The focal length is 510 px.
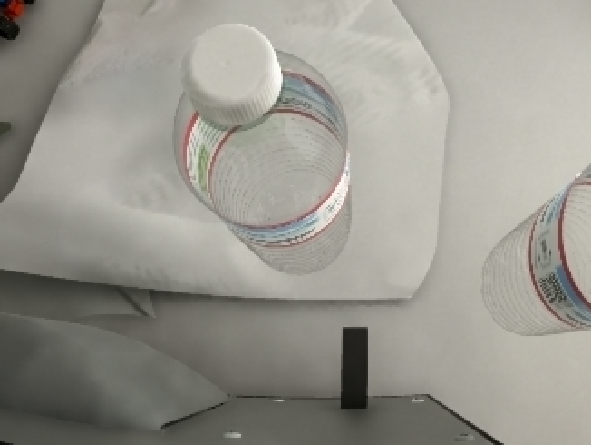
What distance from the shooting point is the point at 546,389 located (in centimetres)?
28.1

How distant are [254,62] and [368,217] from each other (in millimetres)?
198

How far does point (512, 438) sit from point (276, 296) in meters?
0.172

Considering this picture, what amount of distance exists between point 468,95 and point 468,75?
0.60 inches

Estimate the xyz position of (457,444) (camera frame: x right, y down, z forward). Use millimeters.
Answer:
(48, 63, 135)

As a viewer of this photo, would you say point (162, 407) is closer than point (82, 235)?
Yes

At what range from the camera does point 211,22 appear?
0.351 metres

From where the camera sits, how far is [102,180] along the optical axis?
314 millimetres

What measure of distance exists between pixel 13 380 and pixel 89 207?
0.527 feet

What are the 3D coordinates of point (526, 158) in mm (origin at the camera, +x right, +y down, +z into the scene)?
(153, -37, 314)

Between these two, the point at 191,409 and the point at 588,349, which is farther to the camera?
the point at 588,349

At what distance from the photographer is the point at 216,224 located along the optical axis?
1.050 feet

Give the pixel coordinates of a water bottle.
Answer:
[301, 166]

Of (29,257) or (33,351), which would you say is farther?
(29,257)

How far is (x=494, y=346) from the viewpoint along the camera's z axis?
0.958 feet

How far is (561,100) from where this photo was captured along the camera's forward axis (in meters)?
0.320

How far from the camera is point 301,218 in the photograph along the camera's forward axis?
0.604ft

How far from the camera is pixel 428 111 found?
0.327 m
